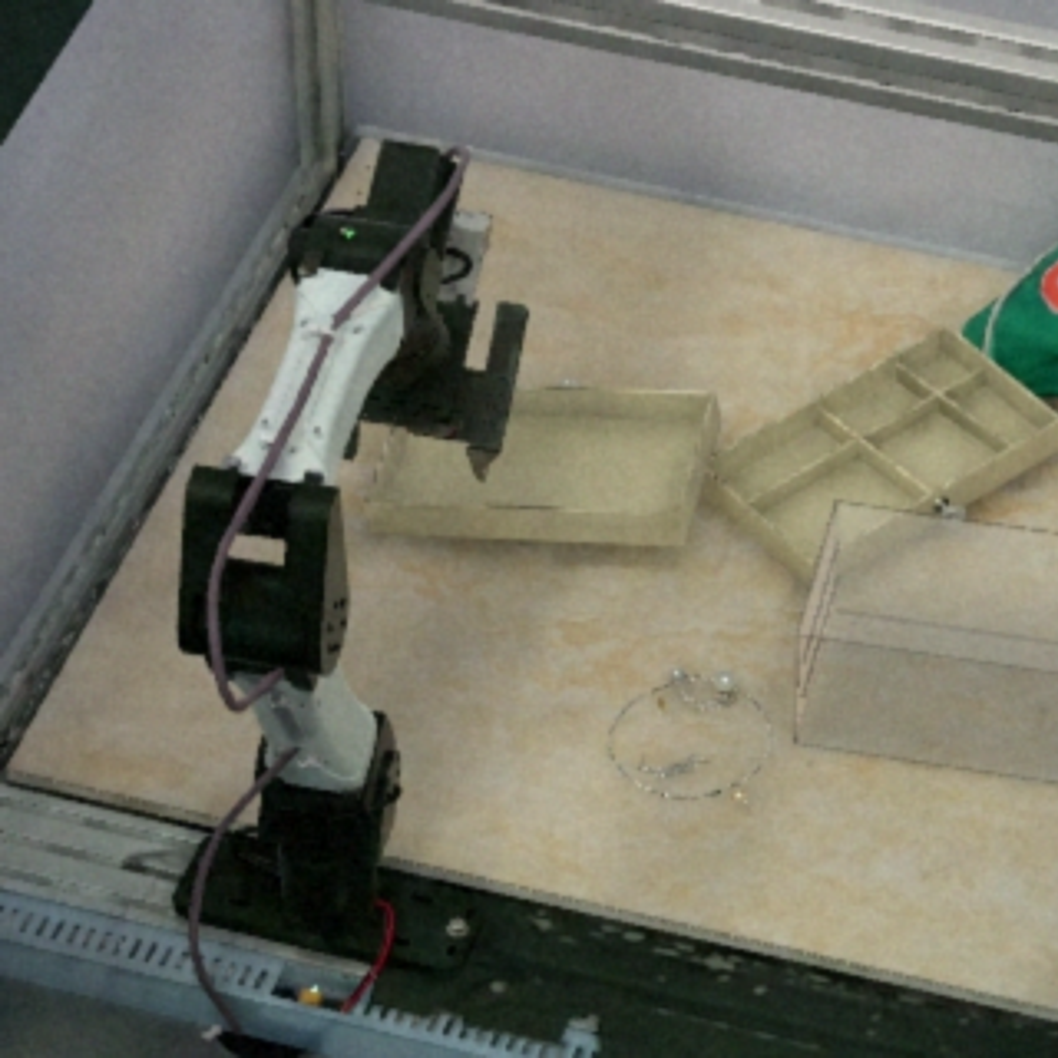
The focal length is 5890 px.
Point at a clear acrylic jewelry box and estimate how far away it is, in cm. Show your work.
Location: (963, 652)
Edge pixels: (962, 769), (999, 522)
Apparent size = √((999 - 962)² + (769 - 522)²) = 250 px
Real size ≈ 17.0 cm
Depth = focal length · real size / apparent size = 5890 · 17.0 / 250 = 400.5 cm
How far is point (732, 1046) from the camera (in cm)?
378.9
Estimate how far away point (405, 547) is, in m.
4.13
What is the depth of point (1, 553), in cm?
406.3
